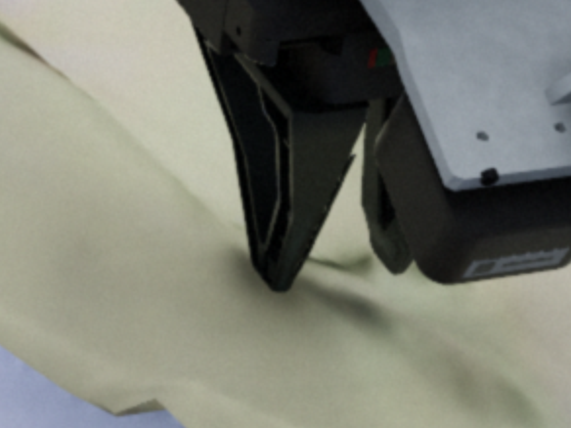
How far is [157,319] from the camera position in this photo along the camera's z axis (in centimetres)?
79.0

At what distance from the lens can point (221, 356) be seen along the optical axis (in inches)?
31.02

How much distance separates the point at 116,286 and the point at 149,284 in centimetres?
1.1

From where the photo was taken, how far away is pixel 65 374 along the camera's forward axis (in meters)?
0.76

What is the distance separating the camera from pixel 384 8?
0.73m

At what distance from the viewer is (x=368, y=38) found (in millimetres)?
751

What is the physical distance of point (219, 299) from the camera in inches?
31.82

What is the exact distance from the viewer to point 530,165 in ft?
2.34

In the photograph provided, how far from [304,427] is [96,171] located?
0.354ft

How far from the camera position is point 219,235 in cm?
84.3

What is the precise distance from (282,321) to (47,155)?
79 millimetres

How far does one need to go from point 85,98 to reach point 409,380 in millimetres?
141

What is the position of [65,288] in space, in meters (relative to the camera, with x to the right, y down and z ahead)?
(-0.053, 0.018, 0.785)

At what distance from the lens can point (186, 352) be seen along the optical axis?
784 millimetres

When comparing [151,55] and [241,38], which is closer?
[241,38]

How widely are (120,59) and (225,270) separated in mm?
119

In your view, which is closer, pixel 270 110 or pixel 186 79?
pixel 270 110

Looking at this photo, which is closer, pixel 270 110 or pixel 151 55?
pixel 270 110

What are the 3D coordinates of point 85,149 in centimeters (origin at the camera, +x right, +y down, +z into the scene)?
(-5.3, -1.7, 85.3)

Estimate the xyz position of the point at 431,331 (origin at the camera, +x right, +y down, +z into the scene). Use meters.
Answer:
(0.038, 0.030, 0.837)

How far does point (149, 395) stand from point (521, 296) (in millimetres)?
144
